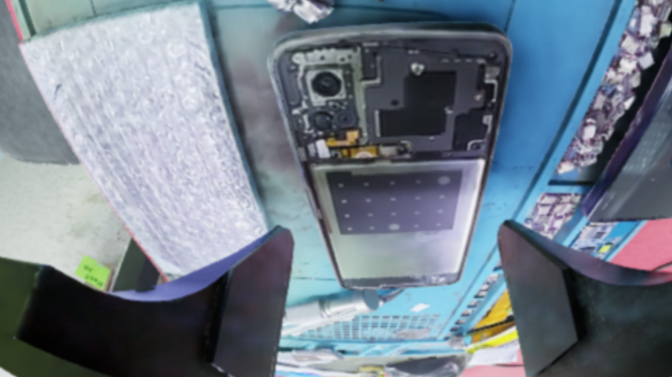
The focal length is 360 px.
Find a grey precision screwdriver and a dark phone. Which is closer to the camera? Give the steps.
Grey precision screwdriver: pixel (299, 315), depth ≈ 23.5 cm
Dark phone: pixel (403, 222), depth ≈ 15.8 cm
Compare the depths: 15.8 < 23.5
Closer: dark phone
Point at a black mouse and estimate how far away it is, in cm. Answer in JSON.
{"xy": [417, 368], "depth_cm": 37.7}
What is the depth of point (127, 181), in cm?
14.1
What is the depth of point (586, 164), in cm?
14.2
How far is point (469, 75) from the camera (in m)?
0.106
